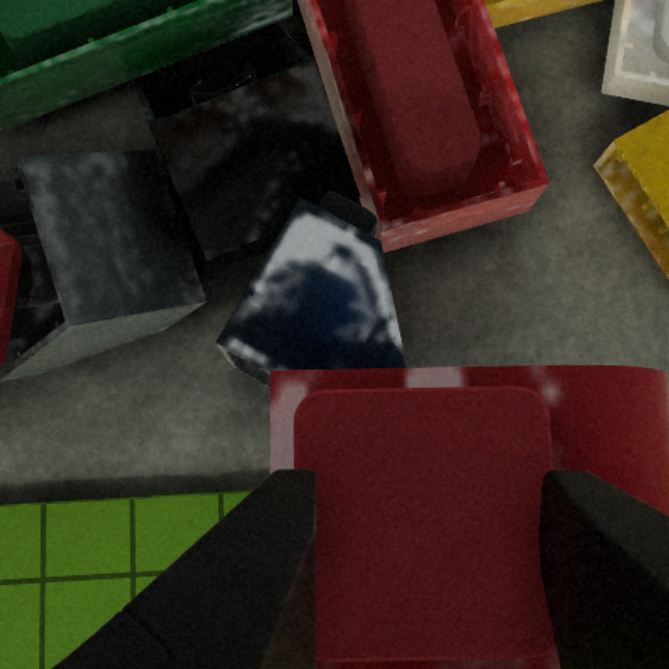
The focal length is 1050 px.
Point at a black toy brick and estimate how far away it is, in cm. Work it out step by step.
Position in the image: (263, 108)
Edge pixels: (170, 177), (333, 112)
Span in the image = √((333 - 170)² + (177 - 112)²) = 175 px
Real span ≈ 3.2 cm
Depth = focal length · real span / span in the image = 1050 · 3.2 / 175 = 19.2 cm
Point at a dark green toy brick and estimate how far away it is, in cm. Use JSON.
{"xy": [37, 16], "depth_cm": 20.0}
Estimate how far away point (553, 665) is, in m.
0.107
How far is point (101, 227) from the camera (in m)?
0.189
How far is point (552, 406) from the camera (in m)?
0.114
